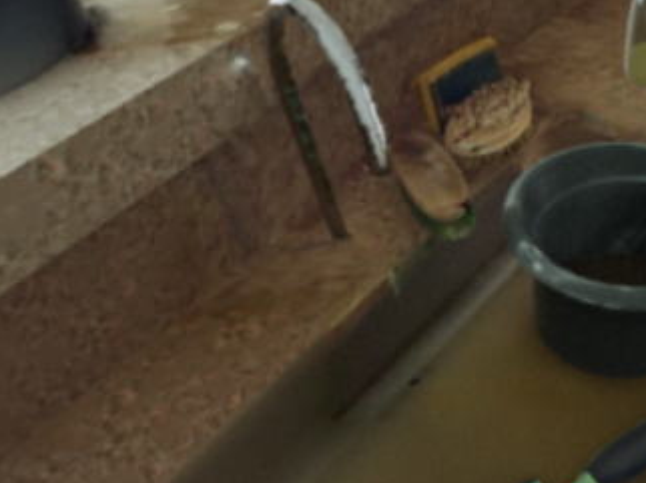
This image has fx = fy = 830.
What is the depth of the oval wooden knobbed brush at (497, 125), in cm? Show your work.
Physical size ≈ 7.0 cm
Opposite edges: (471, 94), (517, 150)
Size in the image = √((517 − 471)² + (150 − 94)²) = 72 px
Depth = focal length × physical size / size in the image = 830 × 7.0 / 72 = 80.7 cm
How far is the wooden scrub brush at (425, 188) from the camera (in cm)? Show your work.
Physical size ≈ 5.9 cm
Opposite edges: (405, 199), (461, 171)
Size in the image = √((461 − 405)² + (199 − 171)²) = 63 px
Depth = focal length × physical size / size in the image = 830 × 5.9 / 63 = 77.7 cm
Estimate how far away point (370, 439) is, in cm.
72.2
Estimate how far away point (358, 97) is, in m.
0.487
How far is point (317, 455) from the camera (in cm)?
71.5
